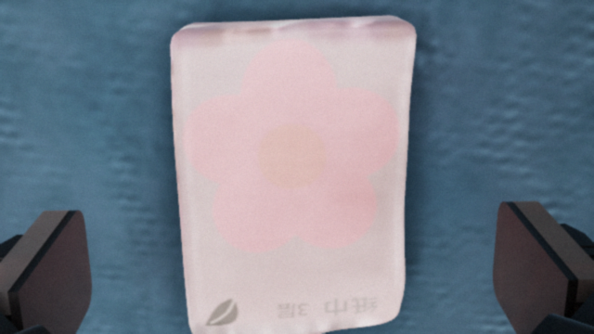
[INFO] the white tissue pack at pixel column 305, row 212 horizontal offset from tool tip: right 0.3 cm
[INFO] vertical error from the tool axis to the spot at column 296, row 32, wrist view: up 4.1 cm
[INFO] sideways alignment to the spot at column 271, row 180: left 0.5 cm
